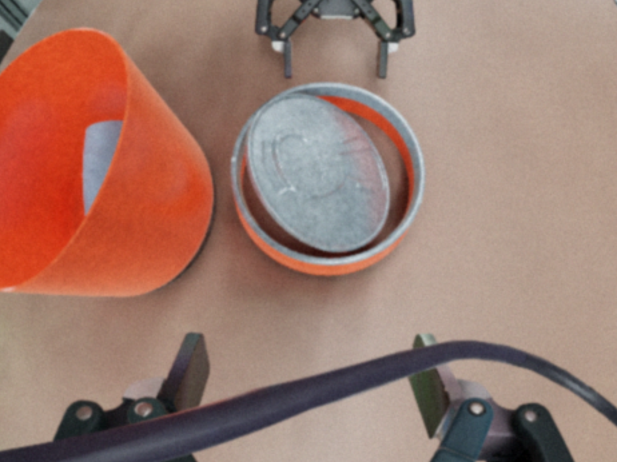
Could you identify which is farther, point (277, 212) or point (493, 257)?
point (493, 257)

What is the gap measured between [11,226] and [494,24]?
2.030 feet

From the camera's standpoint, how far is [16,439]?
0.26 m

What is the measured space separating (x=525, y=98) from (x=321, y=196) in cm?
31.4

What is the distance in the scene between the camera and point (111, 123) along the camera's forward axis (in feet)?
0.77

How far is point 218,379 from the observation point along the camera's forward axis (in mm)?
282

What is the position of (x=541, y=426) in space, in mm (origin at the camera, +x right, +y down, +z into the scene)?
(70, 58, 69)

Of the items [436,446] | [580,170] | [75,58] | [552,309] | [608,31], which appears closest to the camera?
[75,58]

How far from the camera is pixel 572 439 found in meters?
0.26

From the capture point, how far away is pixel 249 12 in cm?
35.5

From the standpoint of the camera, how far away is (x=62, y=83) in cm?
20.6

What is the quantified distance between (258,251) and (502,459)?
0.846ft

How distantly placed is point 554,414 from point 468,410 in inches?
13.62

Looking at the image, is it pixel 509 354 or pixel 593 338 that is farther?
pixel 593 338

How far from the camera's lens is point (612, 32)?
371 millimetres

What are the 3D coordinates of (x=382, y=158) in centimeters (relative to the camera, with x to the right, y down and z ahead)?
(7.4, -7.3, 31.8)

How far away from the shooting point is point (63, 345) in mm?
285

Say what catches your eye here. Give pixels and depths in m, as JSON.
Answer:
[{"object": "large orange can", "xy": [6, 168], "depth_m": 0.200}]
